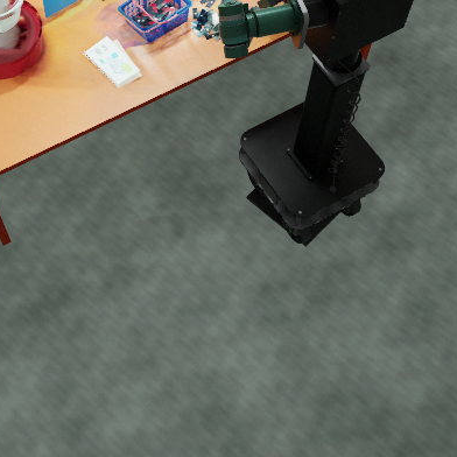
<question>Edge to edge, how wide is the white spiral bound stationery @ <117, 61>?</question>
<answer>Approx. 0.12 m.</answer>
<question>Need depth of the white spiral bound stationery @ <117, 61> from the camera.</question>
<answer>Approx. 3.14 m.</answer>
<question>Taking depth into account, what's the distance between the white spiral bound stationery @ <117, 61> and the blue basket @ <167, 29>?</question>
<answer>Approx. 0.25 m.</answer>
